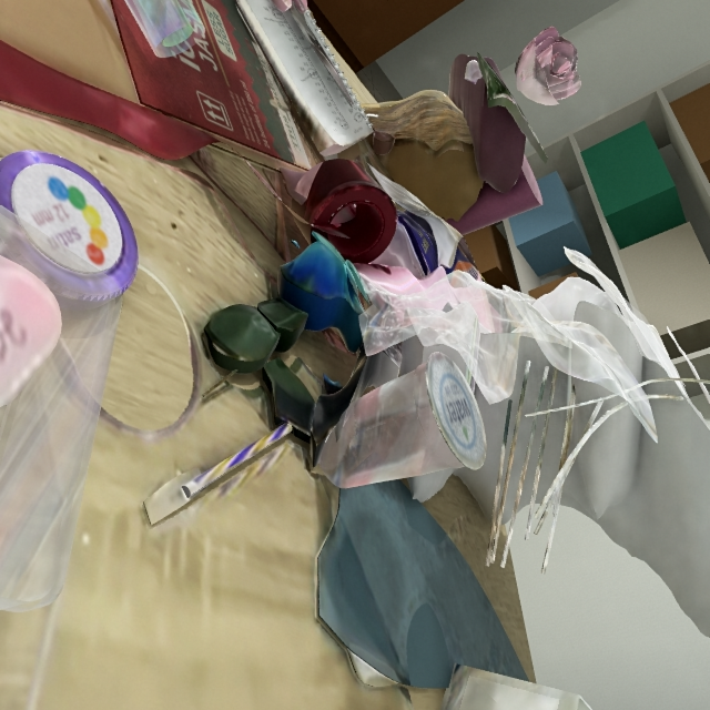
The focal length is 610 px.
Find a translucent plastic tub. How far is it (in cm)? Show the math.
Pixel: (362, 446)
Edges: (334, 428), (478, 407)
Span in the image = sqrt((478 - 334)**2 + (428 - 407)**2) = 146 px
Actual span ~ 8.8 cm
Distance from the camera = focal length * actual span / span in the image = 610 * 8.8 / 146 = 36.8 cm
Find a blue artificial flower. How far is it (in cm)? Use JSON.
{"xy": [307, 288], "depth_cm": 37.4}
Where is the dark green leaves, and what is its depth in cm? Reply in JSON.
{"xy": [241, 333], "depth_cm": 33.1}
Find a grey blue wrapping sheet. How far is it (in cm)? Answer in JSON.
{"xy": [403, 561], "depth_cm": 40.7}
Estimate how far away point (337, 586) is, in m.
0.34
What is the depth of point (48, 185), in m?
0.25
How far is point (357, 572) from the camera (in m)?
0.36
